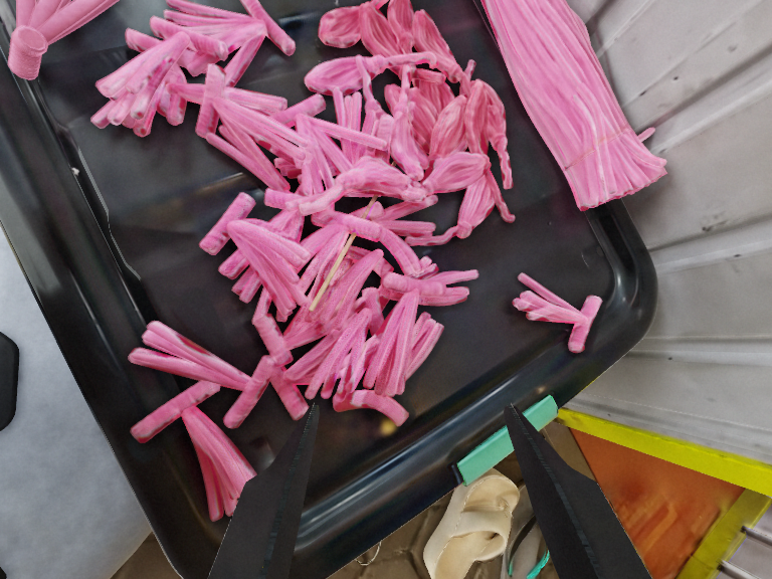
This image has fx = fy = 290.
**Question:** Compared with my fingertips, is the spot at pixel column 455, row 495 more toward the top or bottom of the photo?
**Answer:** bottom

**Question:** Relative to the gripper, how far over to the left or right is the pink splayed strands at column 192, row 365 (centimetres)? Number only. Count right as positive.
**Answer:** -14.1

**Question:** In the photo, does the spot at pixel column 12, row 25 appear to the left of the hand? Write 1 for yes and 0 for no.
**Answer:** 1

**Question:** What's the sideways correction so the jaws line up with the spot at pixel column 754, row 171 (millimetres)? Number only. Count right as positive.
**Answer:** 290

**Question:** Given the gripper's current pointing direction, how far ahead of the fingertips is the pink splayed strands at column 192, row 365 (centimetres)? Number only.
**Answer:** 6.1

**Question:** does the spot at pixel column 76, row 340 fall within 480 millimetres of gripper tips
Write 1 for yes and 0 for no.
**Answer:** 1

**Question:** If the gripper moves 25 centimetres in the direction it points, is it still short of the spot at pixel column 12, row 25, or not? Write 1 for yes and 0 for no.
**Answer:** 0

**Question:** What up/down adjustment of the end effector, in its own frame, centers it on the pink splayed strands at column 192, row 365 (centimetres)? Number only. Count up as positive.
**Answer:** -3.9

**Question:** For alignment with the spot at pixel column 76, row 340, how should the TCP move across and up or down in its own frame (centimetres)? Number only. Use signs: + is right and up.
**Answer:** [-21.3, -2.0]

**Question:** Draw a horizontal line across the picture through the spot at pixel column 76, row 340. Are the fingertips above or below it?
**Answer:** below

